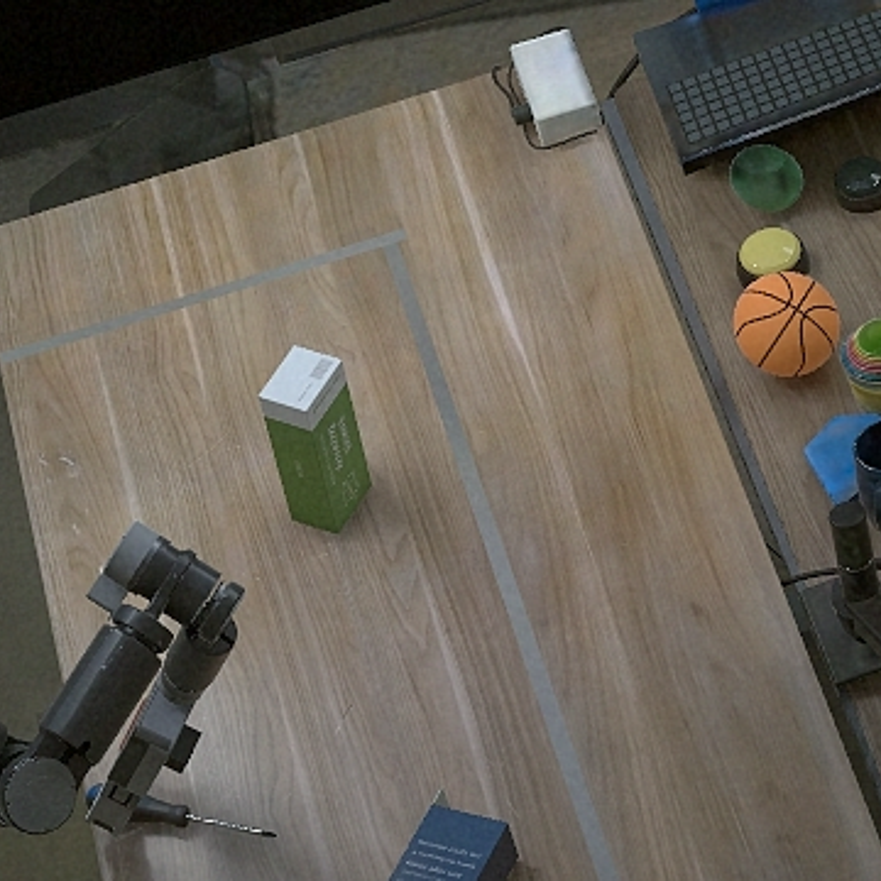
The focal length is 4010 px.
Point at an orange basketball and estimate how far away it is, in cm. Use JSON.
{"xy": [767, 326], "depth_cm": 424.4}
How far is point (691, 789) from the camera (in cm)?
390.4
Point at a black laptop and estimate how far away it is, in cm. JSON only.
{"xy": [823, 47], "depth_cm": 462.5}
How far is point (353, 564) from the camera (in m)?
4.202
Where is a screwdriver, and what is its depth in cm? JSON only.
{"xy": [157, 808], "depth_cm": 400.6}
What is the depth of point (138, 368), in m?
4.473
